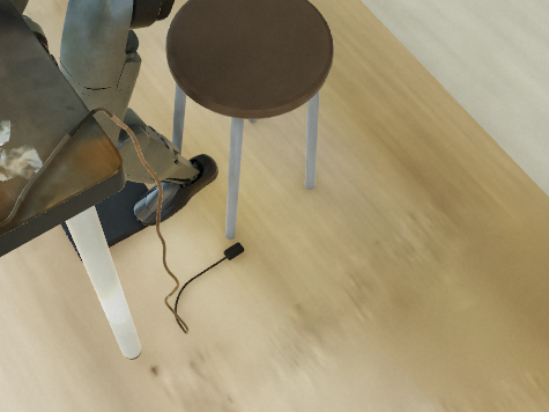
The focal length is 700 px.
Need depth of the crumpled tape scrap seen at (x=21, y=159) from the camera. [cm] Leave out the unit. 60.2
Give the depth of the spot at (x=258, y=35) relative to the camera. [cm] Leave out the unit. 115.3
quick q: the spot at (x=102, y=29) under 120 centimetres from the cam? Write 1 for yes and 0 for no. 1
